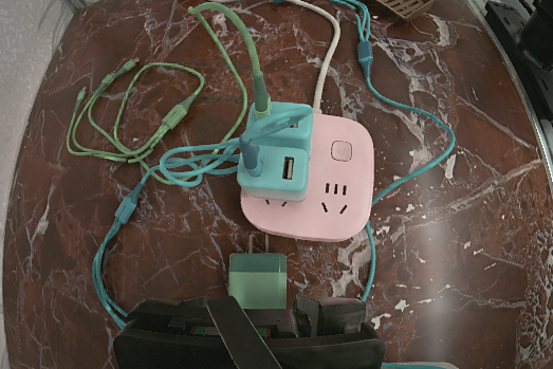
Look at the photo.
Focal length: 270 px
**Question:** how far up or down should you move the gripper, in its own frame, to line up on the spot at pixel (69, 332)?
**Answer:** down 3.1 inches

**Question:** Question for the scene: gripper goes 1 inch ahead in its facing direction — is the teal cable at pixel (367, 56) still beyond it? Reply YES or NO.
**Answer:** YES

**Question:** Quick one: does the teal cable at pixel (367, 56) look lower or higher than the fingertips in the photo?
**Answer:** higher

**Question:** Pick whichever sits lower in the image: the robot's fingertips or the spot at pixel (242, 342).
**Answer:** the spot at pixel (242, 342)

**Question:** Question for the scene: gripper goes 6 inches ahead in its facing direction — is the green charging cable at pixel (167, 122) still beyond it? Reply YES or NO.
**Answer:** NO

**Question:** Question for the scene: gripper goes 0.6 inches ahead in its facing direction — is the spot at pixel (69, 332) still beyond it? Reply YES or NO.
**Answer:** YES

